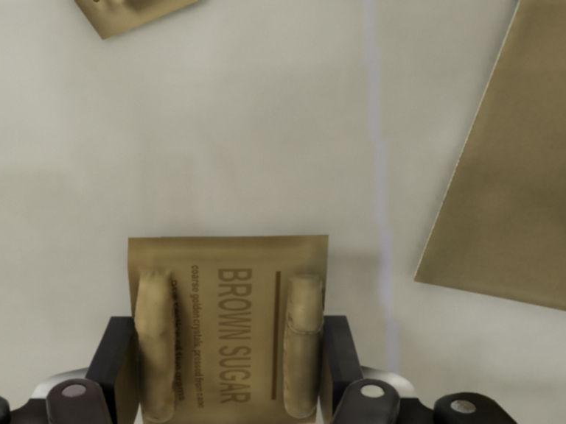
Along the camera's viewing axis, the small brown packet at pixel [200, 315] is 196 millimetres out.
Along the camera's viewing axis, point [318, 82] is 210 millimetres out.
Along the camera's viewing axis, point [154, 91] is 209 millimetres out.
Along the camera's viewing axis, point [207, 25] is 201 millimetres out.
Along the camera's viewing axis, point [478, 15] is 204 millimetres out.
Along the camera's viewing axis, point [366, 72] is 209 millimetres out.
